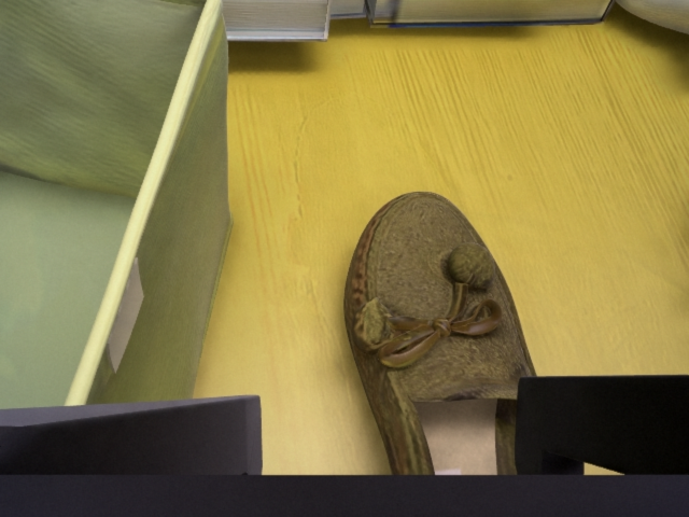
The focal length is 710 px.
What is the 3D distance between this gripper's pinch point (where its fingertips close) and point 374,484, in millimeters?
82

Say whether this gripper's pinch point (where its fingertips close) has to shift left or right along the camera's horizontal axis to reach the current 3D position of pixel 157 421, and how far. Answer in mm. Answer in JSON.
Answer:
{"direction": "left", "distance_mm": 22}

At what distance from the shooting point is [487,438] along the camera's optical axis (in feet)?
1.148

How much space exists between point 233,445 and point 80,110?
0.307 metres

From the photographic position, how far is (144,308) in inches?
10.58

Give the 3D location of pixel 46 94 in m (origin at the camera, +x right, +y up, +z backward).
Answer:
(-0.146, 0.081, -0.348)

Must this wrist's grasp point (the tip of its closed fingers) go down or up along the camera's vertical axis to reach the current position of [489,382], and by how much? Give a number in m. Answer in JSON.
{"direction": "down", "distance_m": 0.029}

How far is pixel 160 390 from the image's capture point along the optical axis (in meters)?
0.294

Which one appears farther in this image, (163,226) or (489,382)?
(489,382)

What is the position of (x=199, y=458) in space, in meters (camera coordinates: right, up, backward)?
(-0.014, -0.020, -0.070)

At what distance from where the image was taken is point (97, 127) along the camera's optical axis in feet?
1.186

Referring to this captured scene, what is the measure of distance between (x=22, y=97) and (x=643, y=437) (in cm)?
35.8

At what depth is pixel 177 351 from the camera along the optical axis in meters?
0.310

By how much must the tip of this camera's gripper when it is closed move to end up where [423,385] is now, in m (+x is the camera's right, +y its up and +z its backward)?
(0.029, -0.031, -0.209)

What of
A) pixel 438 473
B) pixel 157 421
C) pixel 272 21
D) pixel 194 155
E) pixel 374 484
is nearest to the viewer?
pixel 374 484

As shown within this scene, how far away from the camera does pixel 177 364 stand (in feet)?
1.015

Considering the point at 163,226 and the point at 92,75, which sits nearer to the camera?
the point at 163,226

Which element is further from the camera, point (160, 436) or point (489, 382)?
point (489, 382)

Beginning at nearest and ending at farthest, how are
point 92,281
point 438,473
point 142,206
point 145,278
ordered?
point 142,206, point 145,278, point 438,473, point 92,281

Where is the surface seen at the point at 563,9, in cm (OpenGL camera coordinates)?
(16.3, 18.5, -52.5)

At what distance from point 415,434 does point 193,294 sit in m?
0.121

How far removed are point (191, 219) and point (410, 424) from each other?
0.134 meters

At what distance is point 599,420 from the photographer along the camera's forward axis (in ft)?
0.251

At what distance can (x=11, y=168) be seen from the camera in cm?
41.3

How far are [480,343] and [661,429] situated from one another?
0.885 feet

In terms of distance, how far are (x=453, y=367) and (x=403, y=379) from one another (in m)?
0.024

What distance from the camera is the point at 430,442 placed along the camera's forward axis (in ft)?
1.127
